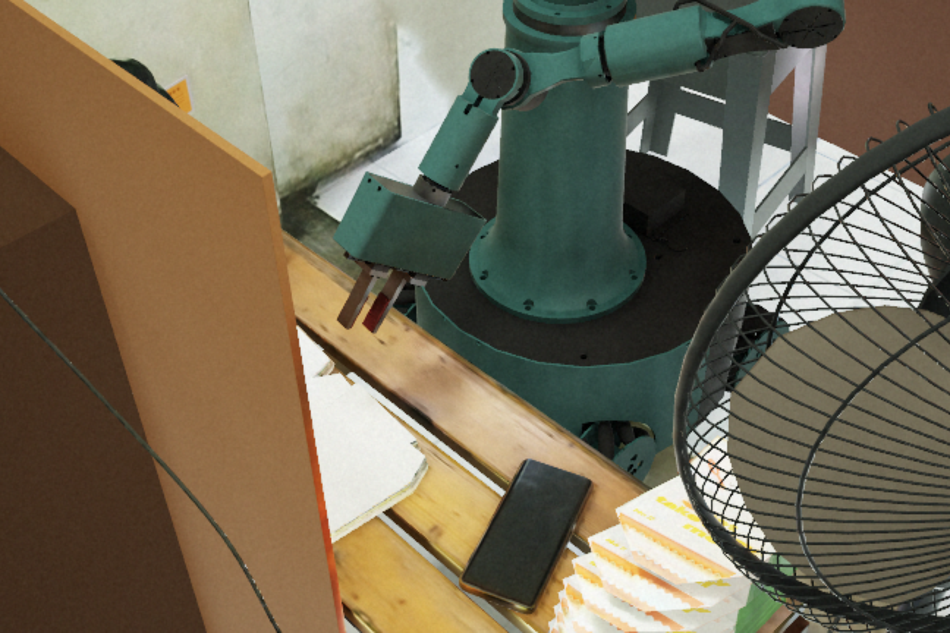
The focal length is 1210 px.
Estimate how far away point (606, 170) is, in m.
1.53
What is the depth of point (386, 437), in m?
1.26
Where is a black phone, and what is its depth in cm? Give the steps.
Location: (518, 556)
Edge pixels: (491, 518), (563, 552)
Size in the image = √((563 - 491)² + (552 - 518)²) = 80 px
True size ≈ 7.9 cm
Depth = focal length × true size / size in the image = 1210 × 7.9 / 80 = 119.5 cm
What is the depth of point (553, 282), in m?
1.63
